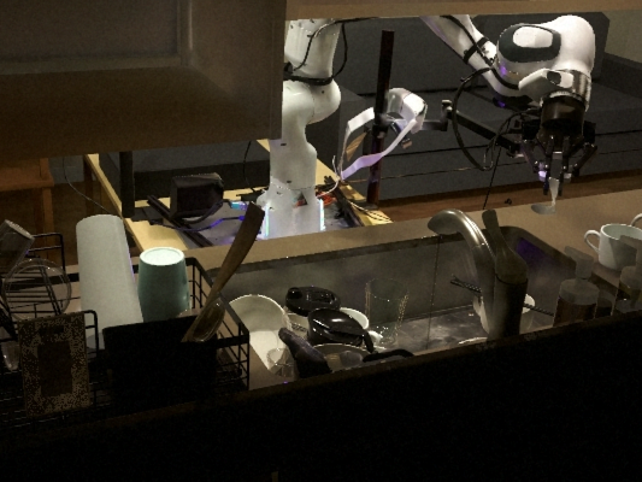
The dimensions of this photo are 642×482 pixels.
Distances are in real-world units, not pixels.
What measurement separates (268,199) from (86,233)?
849mm

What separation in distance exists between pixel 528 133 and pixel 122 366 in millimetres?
919

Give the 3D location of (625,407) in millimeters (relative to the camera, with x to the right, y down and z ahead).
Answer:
(491, 269, 1399)

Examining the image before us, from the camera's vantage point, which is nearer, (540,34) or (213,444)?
(213,444)

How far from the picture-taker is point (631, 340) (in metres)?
1.327

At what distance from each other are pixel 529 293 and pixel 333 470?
0.847 meters

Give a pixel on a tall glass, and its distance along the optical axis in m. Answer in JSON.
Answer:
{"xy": [378, 303], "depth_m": 1.704}

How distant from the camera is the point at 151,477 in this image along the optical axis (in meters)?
1.050

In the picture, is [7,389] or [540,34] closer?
[7,389]

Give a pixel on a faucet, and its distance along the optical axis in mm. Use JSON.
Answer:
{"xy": [507, 305], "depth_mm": 1319}

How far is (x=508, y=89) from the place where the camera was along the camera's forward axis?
1660mm

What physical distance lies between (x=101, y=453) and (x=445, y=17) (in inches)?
42.61

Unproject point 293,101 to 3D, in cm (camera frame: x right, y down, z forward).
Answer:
(-6.2, -30.9, 192.2)

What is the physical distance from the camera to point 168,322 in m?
1.192

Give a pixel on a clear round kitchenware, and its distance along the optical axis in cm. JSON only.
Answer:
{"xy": [42, 282], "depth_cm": 112.9}

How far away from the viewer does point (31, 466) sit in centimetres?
97.5

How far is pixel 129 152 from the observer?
2.218 m

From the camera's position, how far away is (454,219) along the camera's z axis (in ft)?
4.690

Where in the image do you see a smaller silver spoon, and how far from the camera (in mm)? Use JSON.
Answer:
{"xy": [542, 207], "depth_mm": 1608}

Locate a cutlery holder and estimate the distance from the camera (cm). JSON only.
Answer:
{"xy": [140, 344], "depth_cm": 118.7}

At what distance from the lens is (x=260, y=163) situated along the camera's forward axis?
2.509 metres
